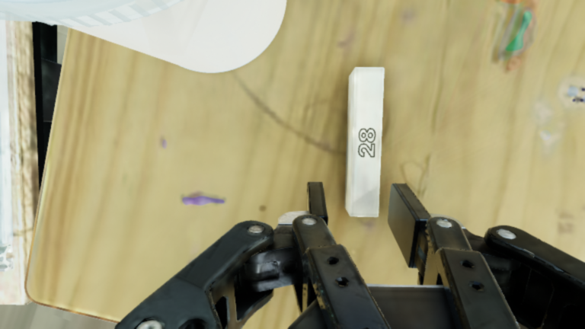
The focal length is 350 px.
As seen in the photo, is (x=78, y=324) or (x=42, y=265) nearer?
(x=42, y=265)

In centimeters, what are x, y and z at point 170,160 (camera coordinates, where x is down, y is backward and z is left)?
(-0.2, -20.7, 7.2)

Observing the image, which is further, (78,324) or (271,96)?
(78,324)

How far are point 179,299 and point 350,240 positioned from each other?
5.35 inches

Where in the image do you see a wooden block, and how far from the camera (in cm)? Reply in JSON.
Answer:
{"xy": [362, 186], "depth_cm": 17.9}

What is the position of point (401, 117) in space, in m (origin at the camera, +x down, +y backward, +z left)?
(-0.027, -0.201, -0.062)

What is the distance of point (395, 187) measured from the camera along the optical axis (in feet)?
0.521

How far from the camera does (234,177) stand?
8.13 inches

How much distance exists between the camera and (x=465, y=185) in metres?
0.202

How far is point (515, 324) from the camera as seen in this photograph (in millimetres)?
74

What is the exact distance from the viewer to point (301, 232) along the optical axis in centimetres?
11.5

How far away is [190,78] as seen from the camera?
20.4 centimetres

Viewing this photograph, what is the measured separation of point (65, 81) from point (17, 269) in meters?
0.420

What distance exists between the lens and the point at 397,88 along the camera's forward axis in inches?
7.87

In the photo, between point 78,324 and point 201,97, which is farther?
point 78,324

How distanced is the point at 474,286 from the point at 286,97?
0.142 m

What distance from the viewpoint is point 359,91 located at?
0.176 meters

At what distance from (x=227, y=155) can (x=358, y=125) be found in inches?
3.06
